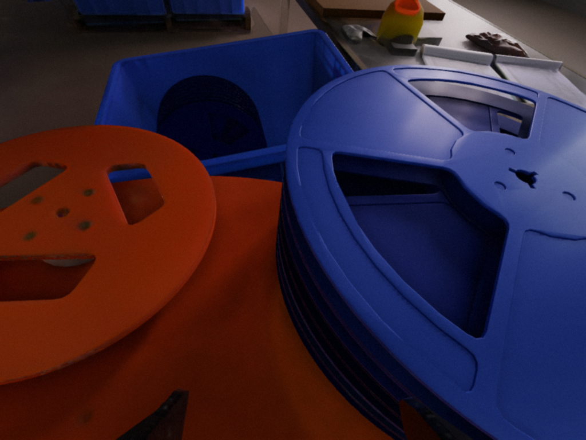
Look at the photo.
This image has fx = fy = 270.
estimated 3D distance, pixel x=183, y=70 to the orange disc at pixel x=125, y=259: 72.6 cm.
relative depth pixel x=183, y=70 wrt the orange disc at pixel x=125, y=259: 53.4 cm.
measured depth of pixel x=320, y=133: 18.8 cm.
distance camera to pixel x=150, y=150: 31.4 cm.
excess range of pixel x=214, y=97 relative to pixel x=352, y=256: 60.3 cm.
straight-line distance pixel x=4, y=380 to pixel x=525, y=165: 38.1 cm.
